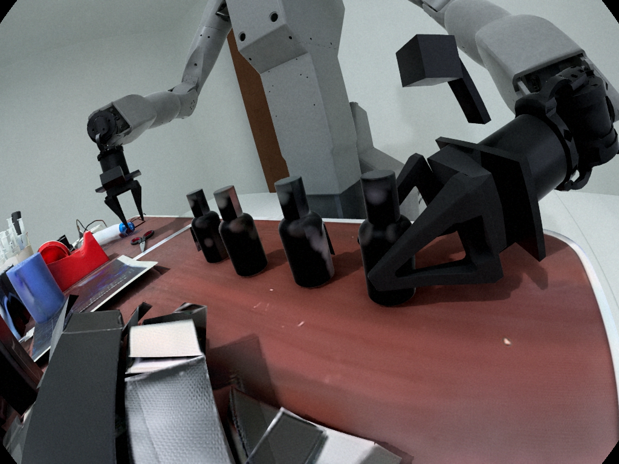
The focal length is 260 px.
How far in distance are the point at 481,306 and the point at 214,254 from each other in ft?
0.876

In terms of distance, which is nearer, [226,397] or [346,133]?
[226,397]

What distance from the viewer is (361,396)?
110 millimetres

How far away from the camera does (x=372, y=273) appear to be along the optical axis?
0.144 m

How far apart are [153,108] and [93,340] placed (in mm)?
619

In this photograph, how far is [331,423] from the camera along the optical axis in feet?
0.326

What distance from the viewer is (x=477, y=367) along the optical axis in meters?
0.101

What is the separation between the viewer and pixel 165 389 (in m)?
0.086

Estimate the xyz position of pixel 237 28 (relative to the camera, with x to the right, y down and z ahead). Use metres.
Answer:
(-0.197, -0.556, 0.527)

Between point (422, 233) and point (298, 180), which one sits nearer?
point (422, 233)

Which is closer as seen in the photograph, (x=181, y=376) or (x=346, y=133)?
(x=181, y=376)

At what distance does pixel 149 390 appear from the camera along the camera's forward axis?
8.4cm

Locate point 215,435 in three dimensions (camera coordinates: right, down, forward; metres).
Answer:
(-0.035, 0.075, 0.070)

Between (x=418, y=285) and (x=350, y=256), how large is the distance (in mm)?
98

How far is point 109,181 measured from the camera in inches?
13.39

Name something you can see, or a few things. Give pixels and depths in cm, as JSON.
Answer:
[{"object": "black bottle", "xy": [315, 265], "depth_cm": 19.5}, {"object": "blue cylinder", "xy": [37, 282], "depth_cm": 23.2}]

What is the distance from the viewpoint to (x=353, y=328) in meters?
0.155

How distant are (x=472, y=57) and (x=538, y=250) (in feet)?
0.998
